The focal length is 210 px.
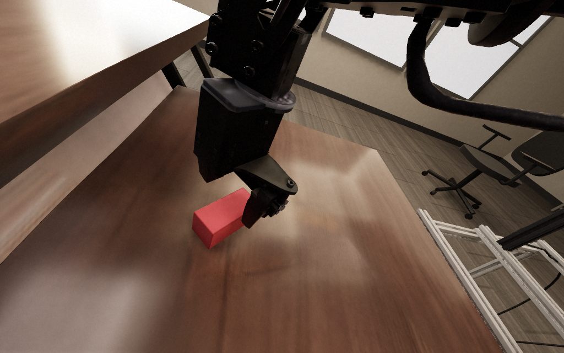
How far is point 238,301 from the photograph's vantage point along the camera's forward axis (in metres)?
0.174

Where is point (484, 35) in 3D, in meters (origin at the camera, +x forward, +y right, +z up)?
(0.076, 0.075, 0.052)

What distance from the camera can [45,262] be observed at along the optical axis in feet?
0.487

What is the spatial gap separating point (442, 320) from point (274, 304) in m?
0.201

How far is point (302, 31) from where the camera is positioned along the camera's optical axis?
0.103 meters

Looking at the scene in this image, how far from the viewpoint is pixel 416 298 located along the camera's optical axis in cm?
24.1

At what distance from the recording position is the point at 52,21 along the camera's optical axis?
13.9cm

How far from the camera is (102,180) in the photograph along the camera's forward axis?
8.17 inches

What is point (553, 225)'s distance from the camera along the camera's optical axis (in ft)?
1.163

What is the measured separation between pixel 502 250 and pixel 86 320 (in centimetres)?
63.2

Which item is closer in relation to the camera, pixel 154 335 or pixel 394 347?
pixel 154 335

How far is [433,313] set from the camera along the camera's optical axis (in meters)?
0.235

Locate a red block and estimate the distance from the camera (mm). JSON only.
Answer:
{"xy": [217, 222], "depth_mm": 187}

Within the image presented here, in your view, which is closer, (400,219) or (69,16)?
(69,16)

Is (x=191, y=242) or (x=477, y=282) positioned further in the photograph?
(x=477, y=282)

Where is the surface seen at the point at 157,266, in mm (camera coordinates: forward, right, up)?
(172, -104, -75)

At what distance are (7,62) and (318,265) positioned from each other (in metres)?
0.262

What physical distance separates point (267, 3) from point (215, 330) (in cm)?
21.1
